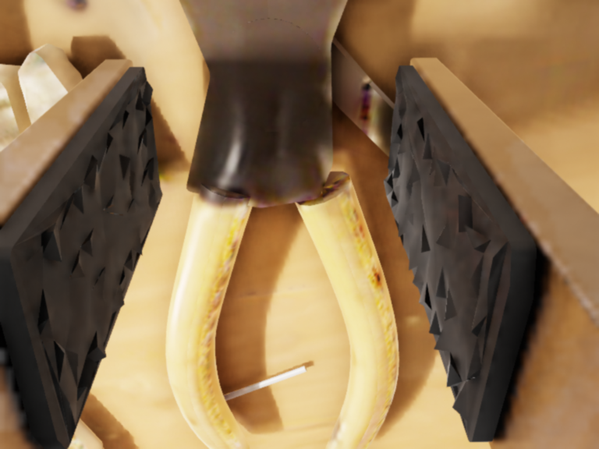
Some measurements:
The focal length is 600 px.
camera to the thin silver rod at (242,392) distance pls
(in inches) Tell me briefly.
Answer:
In this image, the depth of the thin silver rod at (242,392) is roughly 5 in.
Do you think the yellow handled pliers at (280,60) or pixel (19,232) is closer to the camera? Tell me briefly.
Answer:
Of the yellow handled pliers at (280,60) and pixel (19,232), the camera is closer to pixel (19,232).
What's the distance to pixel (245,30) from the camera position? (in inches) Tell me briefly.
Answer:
In this image, the depth of pixel (245,30) is roughly 3 in.
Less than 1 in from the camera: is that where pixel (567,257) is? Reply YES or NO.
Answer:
NO.
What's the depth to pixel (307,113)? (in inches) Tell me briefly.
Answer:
Looking through the camera, pixel (307,113) is about 4 in away.
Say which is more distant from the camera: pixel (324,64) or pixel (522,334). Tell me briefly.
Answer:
Between pixel (522,334) and pixel (324,64), the one that lies farther from the camera is pixel (324,64).
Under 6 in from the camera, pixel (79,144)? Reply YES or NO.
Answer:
YES.
